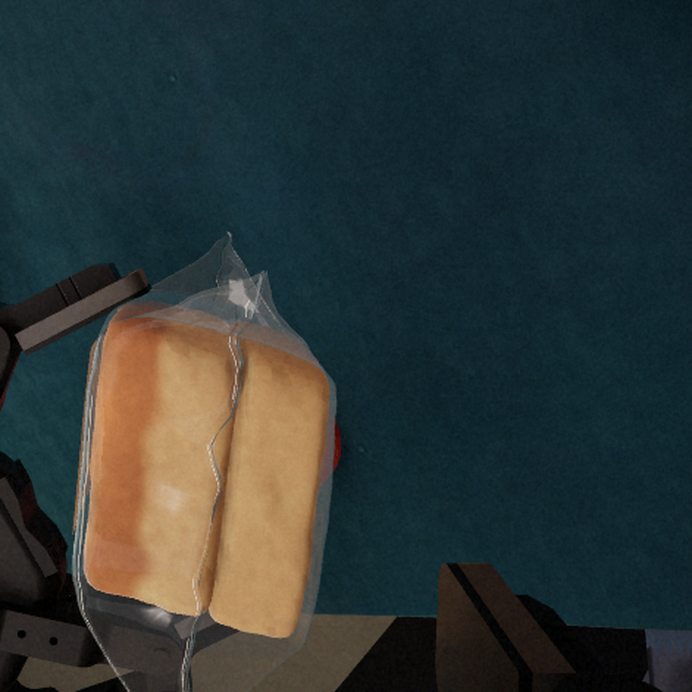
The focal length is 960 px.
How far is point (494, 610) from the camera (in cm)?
12.6
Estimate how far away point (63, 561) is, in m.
0.281
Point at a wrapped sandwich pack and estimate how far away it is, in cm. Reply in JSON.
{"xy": [215, 453], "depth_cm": 19.9}
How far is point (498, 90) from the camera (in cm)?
43.7
